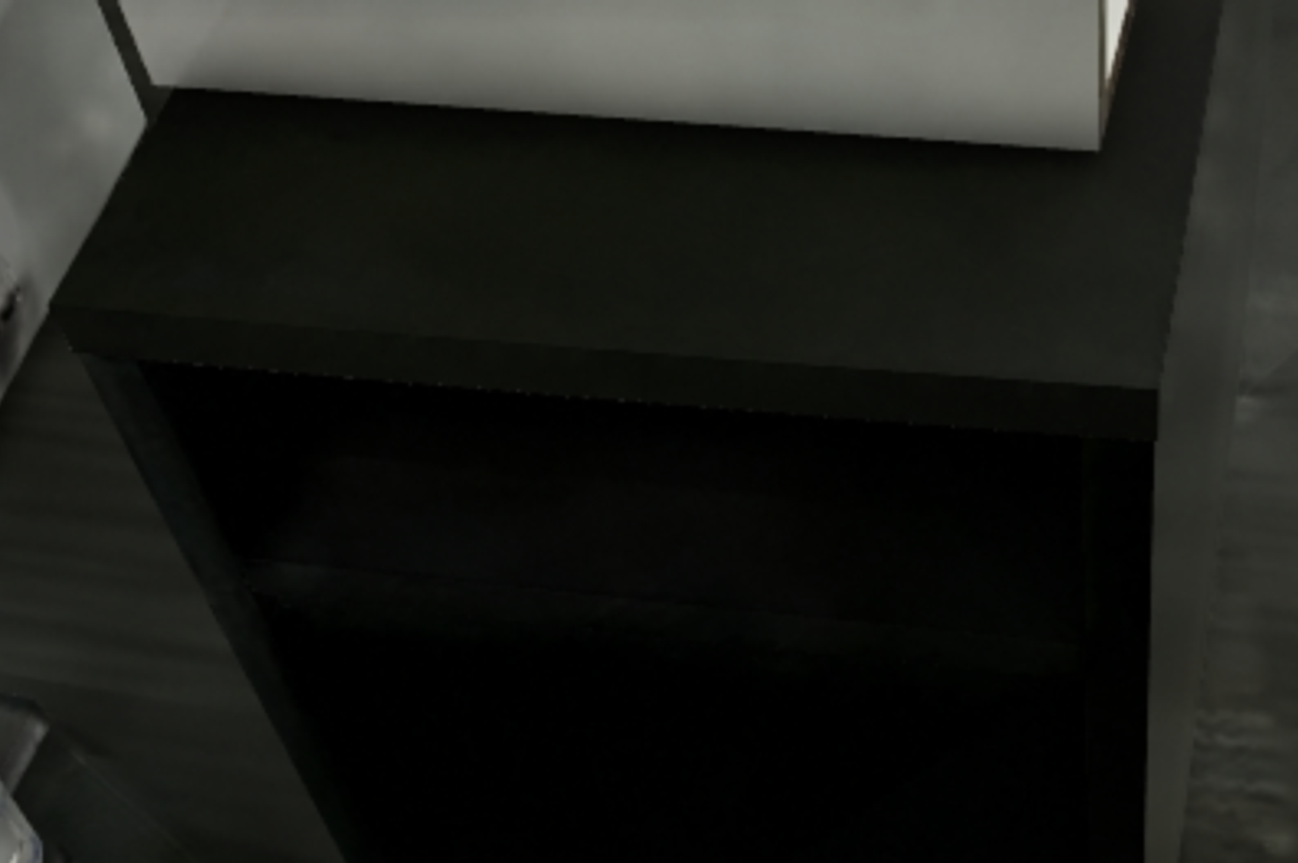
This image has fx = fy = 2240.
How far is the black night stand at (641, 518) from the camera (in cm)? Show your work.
True span ≈ 37.2 cm
Opposite edges: (130, 455), (1212, 590)
Span in the image = √((1212 - 130)² + (590 - 455)²) = 1090 px
Depth = focal length · true span / span in the image = 2240 · 37.2 / 1090 = 76.4 cm
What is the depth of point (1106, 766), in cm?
70.9
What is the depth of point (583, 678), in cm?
75.3
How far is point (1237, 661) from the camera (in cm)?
111.4
